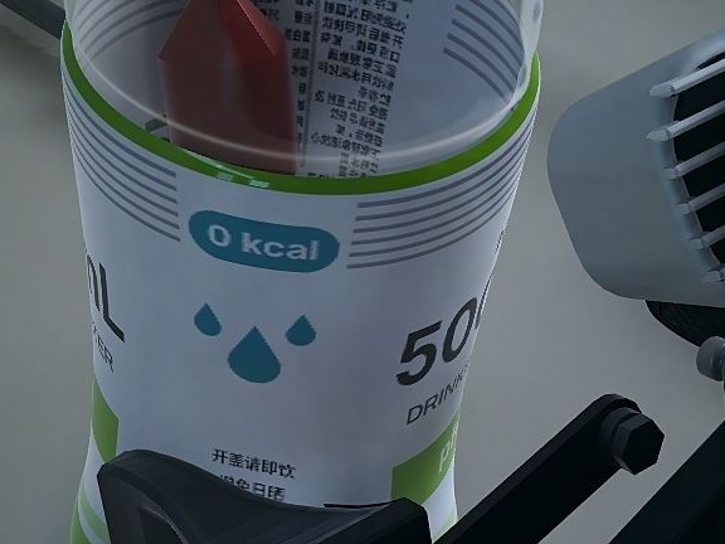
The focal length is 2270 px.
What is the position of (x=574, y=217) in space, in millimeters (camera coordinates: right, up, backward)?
(20, 5, -215)

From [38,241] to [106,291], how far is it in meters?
0.164

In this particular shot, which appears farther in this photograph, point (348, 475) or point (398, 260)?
point (348, 475)

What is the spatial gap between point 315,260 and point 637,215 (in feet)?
0.397

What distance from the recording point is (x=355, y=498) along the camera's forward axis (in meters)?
0.362

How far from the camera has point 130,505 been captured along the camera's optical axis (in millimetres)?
308

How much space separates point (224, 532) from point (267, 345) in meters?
0.062

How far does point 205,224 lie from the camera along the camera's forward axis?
12.57 inches

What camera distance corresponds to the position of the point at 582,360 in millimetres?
495

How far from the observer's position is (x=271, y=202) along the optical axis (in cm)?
31.2

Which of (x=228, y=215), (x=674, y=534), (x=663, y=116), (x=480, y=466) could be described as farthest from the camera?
(x=480, y=466)

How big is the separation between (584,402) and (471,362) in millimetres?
26

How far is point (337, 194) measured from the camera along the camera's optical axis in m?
0.311

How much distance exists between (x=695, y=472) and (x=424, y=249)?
78 mm

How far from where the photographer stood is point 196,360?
0.344m

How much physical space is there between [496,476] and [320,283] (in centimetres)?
15.1

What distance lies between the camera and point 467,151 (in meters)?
0.318

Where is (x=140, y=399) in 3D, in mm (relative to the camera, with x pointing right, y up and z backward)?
(-35, -20, -357)

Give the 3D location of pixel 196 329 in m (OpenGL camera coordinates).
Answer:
(-0.025, -0.009, -0.338)

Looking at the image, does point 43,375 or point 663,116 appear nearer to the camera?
point 663,116

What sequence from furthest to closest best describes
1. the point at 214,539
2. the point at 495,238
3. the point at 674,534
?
the point at 495,238 > the point at 214,539 > the point at 674,534

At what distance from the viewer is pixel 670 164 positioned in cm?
19.8

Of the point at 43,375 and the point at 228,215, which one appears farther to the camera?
the point at 43,375
